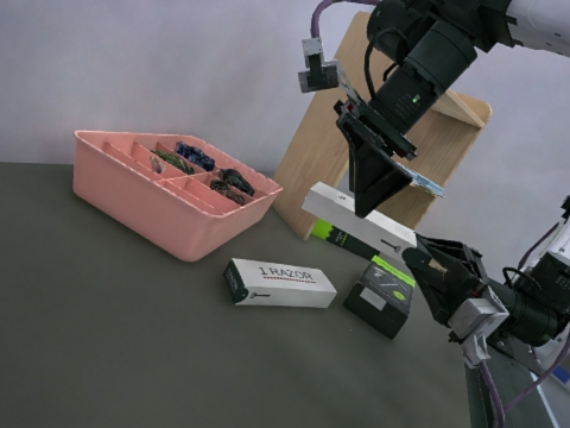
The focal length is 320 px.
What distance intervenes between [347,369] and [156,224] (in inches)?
12.46

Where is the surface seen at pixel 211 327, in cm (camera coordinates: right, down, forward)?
(-8.1, 12.9, 37.5)

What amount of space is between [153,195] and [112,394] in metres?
0.240

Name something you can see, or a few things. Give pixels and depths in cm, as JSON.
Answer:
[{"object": "pink divided organizer box", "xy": [211, 219], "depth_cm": 42.7}, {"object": "white razor box", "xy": [252, 277], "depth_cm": 43.4}]

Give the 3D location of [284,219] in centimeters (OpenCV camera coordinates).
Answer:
(0.2, 1.3, 78.3)

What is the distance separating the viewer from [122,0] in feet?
1.584

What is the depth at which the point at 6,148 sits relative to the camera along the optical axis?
1.569 feet

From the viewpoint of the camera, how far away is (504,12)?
0.266 m

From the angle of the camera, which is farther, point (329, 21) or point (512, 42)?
point (329, 21)

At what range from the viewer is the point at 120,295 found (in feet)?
1.183

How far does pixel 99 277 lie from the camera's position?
370 mm

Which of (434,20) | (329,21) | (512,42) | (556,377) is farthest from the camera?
(329,21)

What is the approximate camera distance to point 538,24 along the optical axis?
0.253 metres

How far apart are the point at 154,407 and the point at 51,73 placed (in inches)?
17.72

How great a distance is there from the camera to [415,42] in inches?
13.59

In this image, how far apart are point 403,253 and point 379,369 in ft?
0.535

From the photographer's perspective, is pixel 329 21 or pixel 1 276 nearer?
pixel 1 276

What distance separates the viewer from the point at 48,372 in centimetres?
26.3
